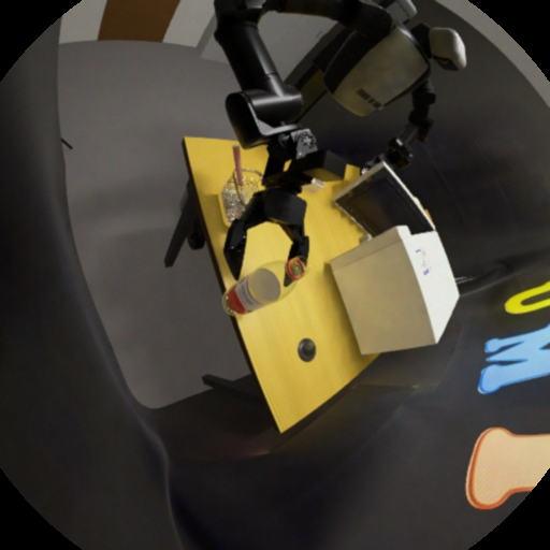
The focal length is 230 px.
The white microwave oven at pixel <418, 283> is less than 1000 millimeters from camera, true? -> Yes
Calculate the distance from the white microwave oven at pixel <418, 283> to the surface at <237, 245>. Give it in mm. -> 408
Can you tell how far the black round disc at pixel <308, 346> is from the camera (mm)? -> 553
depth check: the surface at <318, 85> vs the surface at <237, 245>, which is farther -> surface at <318, 85>
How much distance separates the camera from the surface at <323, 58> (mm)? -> 529
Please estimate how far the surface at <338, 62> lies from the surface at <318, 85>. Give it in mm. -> 247
